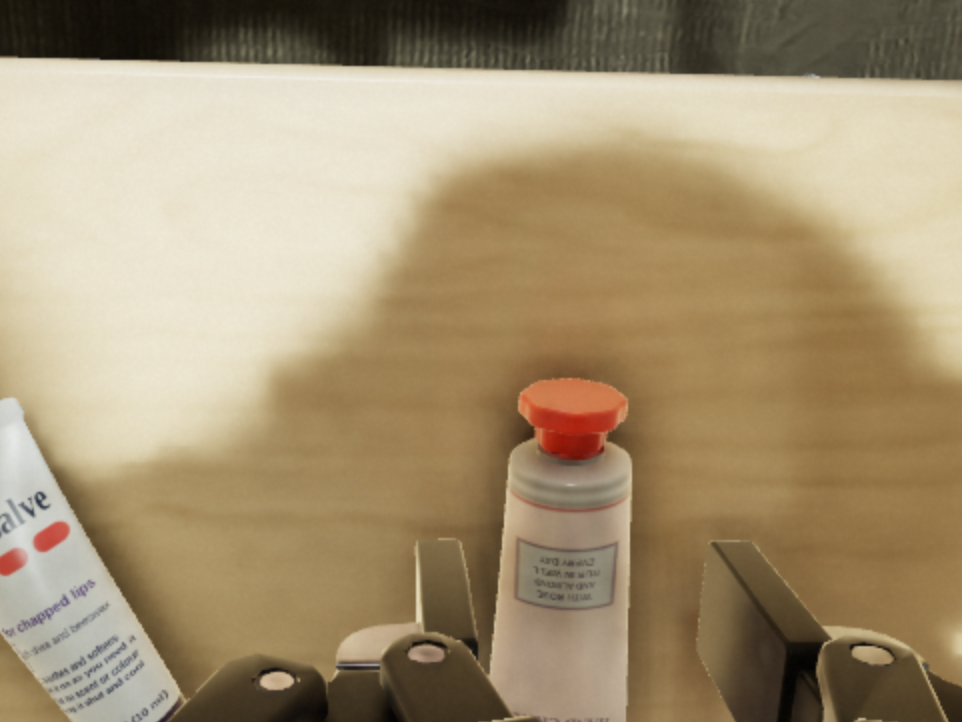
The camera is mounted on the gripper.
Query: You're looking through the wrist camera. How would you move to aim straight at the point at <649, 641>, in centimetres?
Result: Shift 1.7 centimetres to the right and 1.7 centimetres down.
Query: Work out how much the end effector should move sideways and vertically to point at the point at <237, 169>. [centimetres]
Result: 5.7 centimetres to the left and 6.9 centimetres up, then it's aligned.
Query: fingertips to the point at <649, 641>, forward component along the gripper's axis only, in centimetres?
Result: Estimated 1.4 centimetres.
